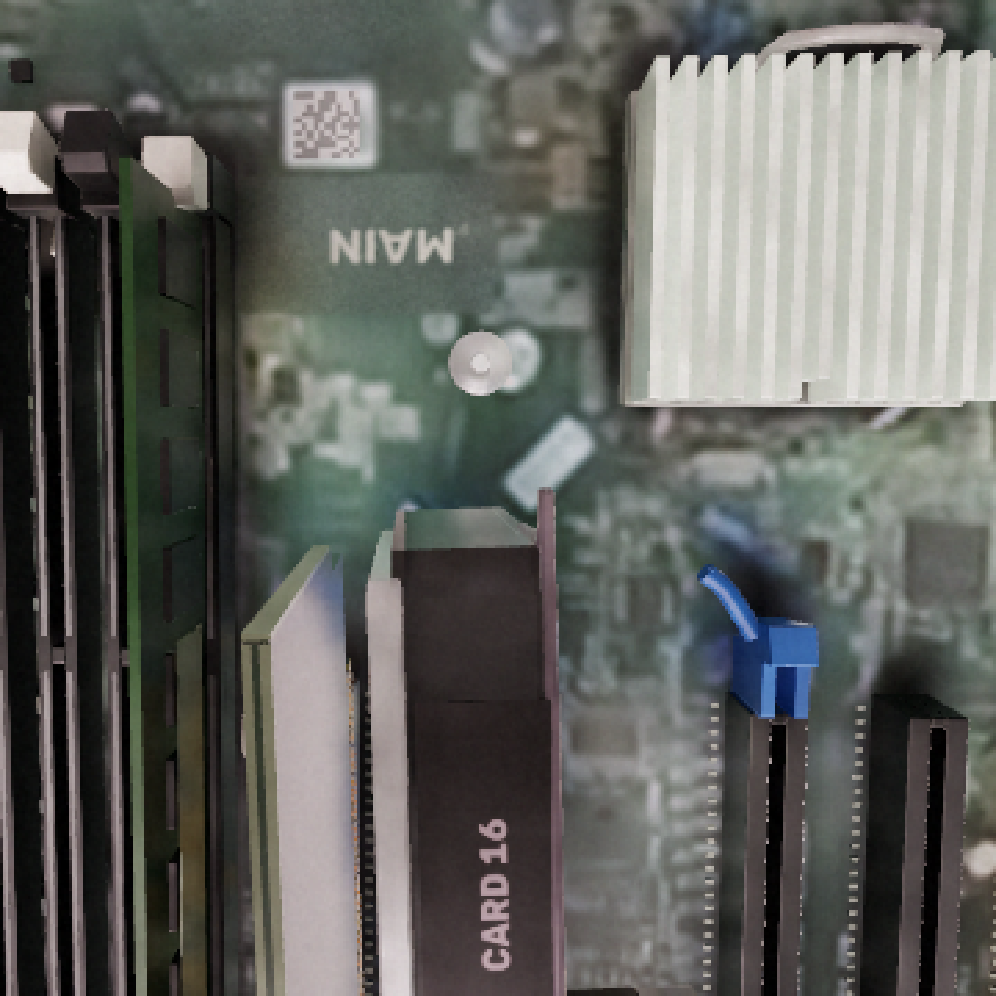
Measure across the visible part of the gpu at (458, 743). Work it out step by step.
Real span ~ 1.1 cm
Opposite edges: (370, 745), (561, 741)
Span in pixels = sqrt((561 - 370)**2 + (745 - 741)**2) = 191 px
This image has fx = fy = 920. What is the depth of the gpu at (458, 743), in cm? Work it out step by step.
Depth = focal length * real span / span in pixels = 920 * 1.1 / 191 = 5.3 cm
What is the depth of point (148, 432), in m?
0.103
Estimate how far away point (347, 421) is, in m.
0.131
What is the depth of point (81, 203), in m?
0.119
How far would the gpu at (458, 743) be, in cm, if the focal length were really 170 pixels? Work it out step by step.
Depth = focal length * real span / span in pixels = 170 * 1.1 / 191 = 1.0 cm
